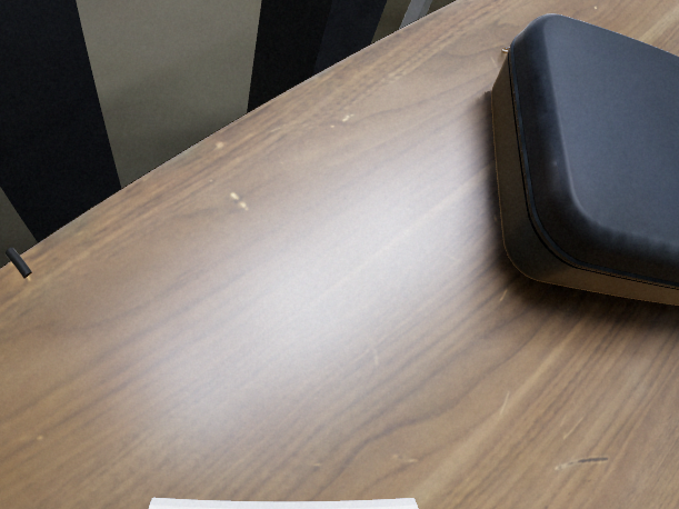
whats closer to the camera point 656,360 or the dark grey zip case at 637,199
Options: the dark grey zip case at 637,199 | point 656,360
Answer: the dark grey zip case at 637,199
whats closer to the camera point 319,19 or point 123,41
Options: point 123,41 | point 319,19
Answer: point 319,19
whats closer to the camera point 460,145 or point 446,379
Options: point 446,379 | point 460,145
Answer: point 446,379
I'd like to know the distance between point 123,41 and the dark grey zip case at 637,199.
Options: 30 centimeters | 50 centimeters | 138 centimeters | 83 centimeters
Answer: 138 centimeters
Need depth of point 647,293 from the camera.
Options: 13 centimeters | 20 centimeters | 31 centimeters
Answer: 31 centimeters
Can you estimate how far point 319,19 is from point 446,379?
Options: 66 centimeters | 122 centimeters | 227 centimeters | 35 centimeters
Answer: 66 centimeters
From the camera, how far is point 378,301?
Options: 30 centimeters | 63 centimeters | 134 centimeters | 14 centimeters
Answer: 30 centimeters
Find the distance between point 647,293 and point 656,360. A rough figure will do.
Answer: 5 centimeters
